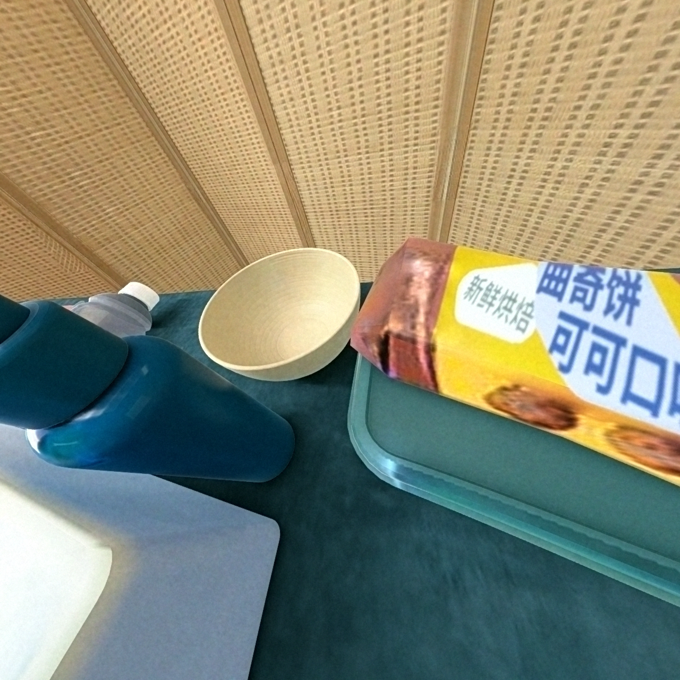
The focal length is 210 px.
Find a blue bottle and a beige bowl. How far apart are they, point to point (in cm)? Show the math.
Blue bottle: at (145, 434), depth ≈ 5.9 cm
Beige bowl: at (275, 309), depth ≈ 20.7 cm
Offset across the image ≈ 5.7 cm
Depth offset = 20.7 - 5.9 = 14.8 cm
Total distance = √(offset across the image² + depth offset²) = √(5.7² + 14.8²) = 15.9 cm
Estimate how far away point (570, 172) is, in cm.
37.9
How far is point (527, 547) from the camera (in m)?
0.10
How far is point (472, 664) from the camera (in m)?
0.08
